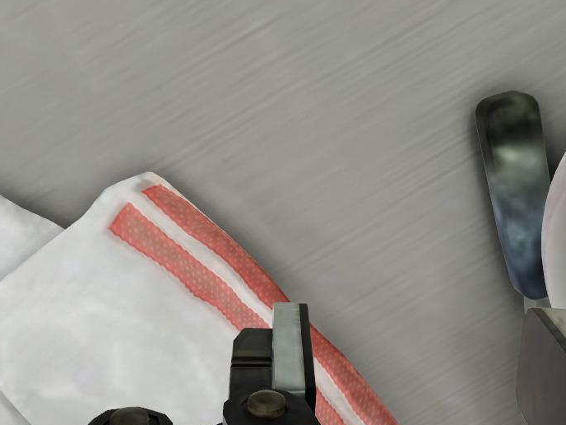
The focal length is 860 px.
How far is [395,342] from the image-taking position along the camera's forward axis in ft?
1.05

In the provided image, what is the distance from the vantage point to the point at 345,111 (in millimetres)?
291

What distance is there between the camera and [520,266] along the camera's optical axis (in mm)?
303

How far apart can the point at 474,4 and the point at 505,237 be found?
8.1cm

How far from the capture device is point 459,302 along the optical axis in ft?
1.05

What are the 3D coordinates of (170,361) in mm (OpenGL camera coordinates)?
(-36, -48, -277)

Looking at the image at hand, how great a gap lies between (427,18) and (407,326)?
0.363 feet

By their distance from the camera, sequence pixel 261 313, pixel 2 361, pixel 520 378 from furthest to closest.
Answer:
pixel 261 313
pixel 2 361
pixel 520 378

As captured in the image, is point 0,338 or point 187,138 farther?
point 187,138

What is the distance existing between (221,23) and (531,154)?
112 millimetres

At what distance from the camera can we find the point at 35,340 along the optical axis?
261mm

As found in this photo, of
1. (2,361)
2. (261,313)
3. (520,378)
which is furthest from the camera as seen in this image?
(261,313)

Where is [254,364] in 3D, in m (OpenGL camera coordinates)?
(-0.005, -0.025, -0.143)

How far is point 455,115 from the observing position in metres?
0.30

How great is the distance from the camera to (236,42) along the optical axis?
27.8 cm

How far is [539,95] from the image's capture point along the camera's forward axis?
0.30 m

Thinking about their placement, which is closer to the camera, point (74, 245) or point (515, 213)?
point (74, 245)

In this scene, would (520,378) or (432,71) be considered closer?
(520,378)

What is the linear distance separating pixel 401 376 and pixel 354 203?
0.07 meters

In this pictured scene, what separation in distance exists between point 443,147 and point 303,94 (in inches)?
2.10

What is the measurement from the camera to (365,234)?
30.5 cm

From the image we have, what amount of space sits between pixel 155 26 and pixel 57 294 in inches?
3.52

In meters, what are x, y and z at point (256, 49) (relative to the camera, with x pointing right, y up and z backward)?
(-0.009, 0.053, -0.280)
